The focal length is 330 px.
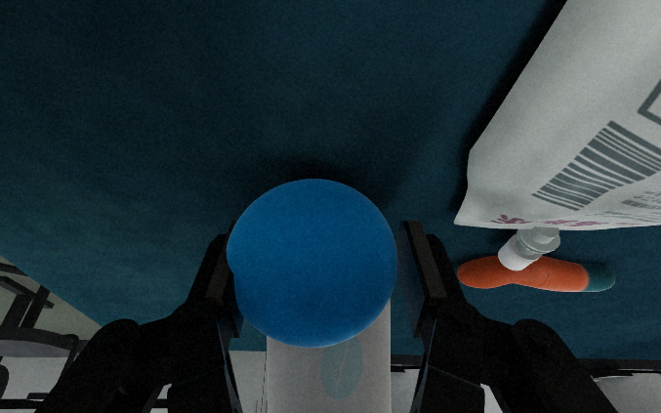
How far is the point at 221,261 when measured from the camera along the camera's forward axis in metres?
0.106

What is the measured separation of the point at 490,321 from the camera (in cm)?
9.4

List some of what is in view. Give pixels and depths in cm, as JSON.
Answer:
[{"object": "orange bent stick", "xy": [582, 274], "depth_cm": 19.8}, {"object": "blue ball", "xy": [326, 281], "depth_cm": 9.3}]

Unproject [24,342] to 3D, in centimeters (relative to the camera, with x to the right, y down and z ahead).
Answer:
(-133.9, 59.4, 142.2)

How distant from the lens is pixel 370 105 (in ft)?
0.332

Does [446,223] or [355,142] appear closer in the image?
[355,142]

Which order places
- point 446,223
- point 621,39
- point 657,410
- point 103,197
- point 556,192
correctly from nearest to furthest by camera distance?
point 621,39 < point 556,192 < point 103,197 < point 446,223 < point 657,410

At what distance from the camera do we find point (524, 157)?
0.099 metres

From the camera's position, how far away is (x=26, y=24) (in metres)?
0.079

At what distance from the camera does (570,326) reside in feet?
1.149

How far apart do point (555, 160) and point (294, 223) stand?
78 millimetres

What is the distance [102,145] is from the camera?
0.373 ft

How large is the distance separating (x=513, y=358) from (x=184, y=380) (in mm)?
82

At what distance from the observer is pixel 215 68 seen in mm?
90

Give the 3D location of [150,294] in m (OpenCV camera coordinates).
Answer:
(-0.136, 0.067, 0.246)

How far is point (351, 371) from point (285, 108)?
0.106 m

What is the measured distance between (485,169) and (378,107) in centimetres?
4.3

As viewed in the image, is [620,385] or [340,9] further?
[620,385]
